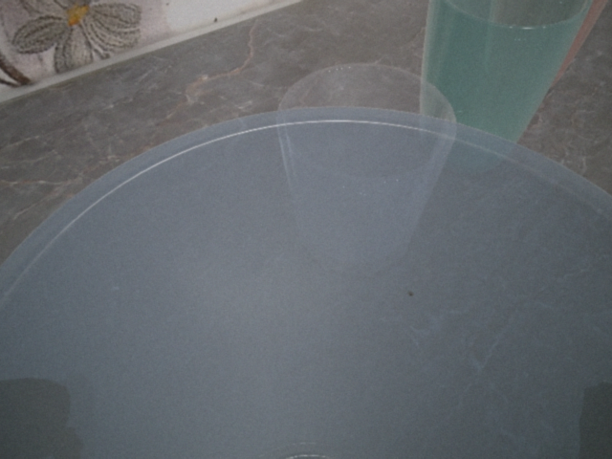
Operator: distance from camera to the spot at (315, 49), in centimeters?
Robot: Roughly 44.5 cm from the viewpoint.
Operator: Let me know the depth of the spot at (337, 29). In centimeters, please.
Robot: Approximately 46.2 cm.
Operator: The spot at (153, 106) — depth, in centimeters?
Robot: 40.3 cm or so.
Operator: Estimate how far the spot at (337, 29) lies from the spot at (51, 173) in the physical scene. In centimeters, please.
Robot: 25.5 cm
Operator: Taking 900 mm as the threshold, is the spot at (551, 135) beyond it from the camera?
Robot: No
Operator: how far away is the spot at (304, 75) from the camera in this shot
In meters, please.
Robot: 0.424 m.
